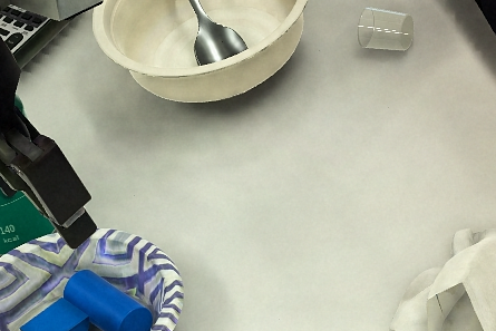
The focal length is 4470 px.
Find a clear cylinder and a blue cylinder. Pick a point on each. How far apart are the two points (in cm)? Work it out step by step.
Clear cylinder: at (370, 23), depth ~ 303.8 cm
Blue cylinder: at (96, 292), depth ~ 290.6 cm
Offset across the image ~ 26.0 cm
Depth offset = 303.8 - 290.6 = 13.2 cm
Total distance = sqrt(offset across the image**2 + depth offset**2) = sqrt(26.0**2 + 13.2**2) = 29.2 cm
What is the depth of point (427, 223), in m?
2.919
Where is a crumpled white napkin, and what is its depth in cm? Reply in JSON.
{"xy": [478, 304], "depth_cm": 280.2}
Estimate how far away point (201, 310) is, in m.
2.915
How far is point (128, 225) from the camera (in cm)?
299.3
